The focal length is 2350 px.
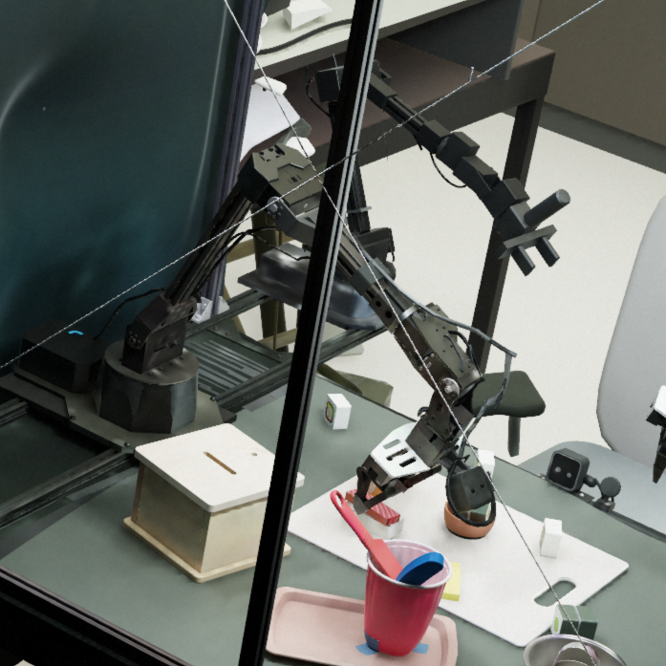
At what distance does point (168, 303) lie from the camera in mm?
2978

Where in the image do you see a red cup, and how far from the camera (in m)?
(407, 616), 2.656 m

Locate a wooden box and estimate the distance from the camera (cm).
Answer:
(216,475), 279.0 cm

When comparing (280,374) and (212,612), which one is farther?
(280,374)

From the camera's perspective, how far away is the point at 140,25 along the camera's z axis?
303.9 cm

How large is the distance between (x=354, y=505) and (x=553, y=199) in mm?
544

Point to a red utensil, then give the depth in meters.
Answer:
[389, 560], 2.694 meters

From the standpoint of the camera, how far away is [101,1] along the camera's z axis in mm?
2955

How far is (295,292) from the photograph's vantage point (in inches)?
137.53

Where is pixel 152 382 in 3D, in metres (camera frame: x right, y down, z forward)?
(-0.230, 0.063, 2.997)

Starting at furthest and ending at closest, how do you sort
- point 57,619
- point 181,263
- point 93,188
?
1. point 181,263
2. point 93,188
3. point 57,619

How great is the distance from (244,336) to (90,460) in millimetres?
495

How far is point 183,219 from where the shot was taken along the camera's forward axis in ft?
10.833

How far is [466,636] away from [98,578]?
1.436 ft

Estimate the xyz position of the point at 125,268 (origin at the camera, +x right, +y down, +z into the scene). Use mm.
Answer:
(-287, -89, 3260)

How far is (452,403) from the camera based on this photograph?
2781 mm

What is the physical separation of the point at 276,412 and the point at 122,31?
1.834 ft

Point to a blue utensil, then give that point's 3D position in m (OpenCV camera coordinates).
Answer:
[428,566], at (0.106, 0.258, 2.603)

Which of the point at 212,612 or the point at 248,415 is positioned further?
the point at 248,415

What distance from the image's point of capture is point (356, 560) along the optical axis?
287.1 cm

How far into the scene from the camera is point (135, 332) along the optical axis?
298.6 centimetres
